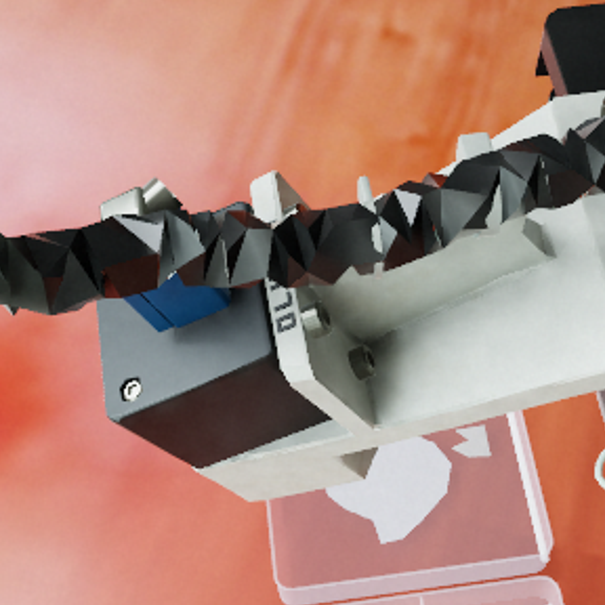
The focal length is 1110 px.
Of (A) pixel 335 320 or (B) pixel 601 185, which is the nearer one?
(B) pixel 601 185

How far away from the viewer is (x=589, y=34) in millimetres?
199

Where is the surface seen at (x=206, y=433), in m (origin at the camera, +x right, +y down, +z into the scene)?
(-0.015, 0.021, 0.178)

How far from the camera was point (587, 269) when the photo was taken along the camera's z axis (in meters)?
0.168

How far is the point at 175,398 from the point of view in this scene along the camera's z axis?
0.167 m

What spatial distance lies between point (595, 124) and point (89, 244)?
0.227ft

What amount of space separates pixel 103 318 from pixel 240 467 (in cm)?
3.4

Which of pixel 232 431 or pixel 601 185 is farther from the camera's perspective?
pixel 232 431

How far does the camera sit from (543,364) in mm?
165

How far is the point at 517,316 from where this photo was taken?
0.171m

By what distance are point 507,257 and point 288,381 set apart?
3.9cm

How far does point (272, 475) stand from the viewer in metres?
0.192

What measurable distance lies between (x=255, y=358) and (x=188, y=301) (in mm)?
13

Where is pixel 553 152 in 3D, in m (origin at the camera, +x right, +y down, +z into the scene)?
(0.034, -0.020, 0.153)

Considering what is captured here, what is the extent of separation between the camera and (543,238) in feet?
0.568

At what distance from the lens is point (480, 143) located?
0.155m

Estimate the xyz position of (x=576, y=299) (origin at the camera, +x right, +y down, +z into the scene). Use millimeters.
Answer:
(41, -1, 167)

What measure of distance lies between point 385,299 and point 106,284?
47 millimetres

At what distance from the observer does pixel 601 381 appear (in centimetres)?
16.2
